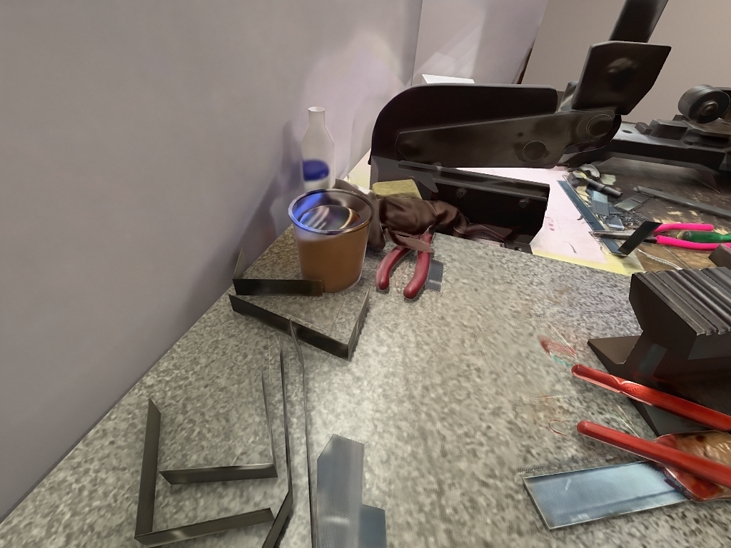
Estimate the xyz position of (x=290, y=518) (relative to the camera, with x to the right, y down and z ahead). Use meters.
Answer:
(-0.048, 0.156, 0.217)

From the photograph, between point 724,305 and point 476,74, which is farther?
point 476,74

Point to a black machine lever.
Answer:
(629, 53)

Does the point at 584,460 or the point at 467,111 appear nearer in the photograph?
the point at 584,460

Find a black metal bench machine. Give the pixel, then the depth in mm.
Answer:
[458,112], 458 mm

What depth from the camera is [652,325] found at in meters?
0.244

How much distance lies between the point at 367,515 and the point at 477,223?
1.302ft

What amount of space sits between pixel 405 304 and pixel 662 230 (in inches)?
18.67

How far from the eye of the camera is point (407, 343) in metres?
0.326

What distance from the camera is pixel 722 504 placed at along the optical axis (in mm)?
236

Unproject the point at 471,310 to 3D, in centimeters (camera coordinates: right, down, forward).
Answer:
(11.4, 3.9, 36.4)

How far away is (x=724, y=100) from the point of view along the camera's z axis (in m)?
0.628

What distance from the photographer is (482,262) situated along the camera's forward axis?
427 millimetres

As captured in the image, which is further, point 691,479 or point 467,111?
point 467,111

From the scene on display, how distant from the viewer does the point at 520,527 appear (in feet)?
0.720

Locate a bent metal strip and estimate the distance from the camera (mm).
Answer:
(308, 288), 359 mm

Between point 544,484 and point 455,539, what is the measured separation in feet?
0.242

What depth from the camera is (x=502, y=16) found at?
815 millimetres

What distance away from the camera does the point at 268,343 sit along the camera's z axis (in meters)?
0.317

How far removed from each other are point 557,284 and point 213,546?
1.331 ft
